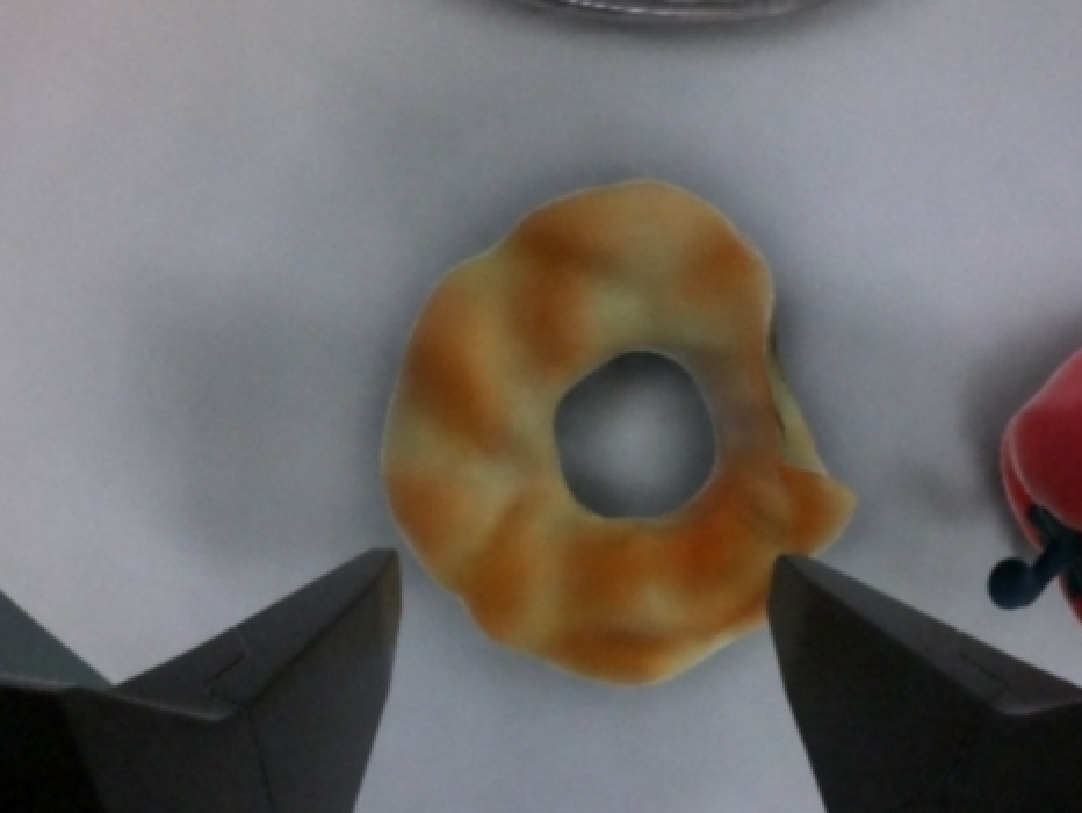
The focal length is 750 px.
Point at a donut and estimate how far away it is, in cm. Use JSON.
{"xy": [621, 284], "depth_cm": 13.4}
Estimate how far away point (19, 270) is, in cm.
16.3
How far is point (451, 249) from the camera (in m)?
0.156
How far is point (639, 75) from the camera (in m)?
0.142
